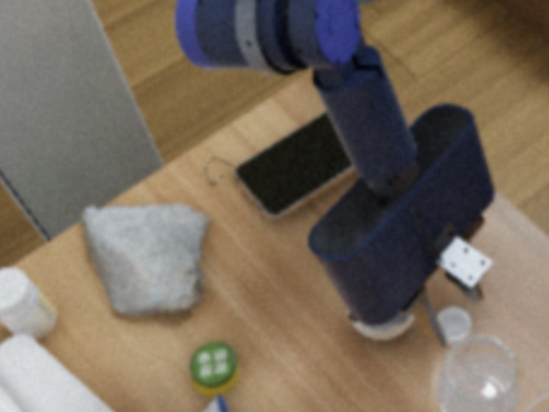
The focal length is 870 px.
Between the white rolls near (63, 410) and the clear jar near (487, 403), the one more in the foreground is the clear jar.
Weighing the grey cloth near (140, 249) against the surface at (191, 75) for camera distance, the nearer is the grey cloth near (140, 249).
The camera's distance to the surface at (381, 18) is greater than its distance to the surface at (333, 295) by 115.1 cm.
The range from the camera to the black phone near (270, 172) is 87.8 cm.
Comparing the surface at (10, 210) and the surface at (215, 230), the smaller distance from the camera belongs to the surface at (215, 230).
The depth at the surface at (160, 3) is 208.0 cm.
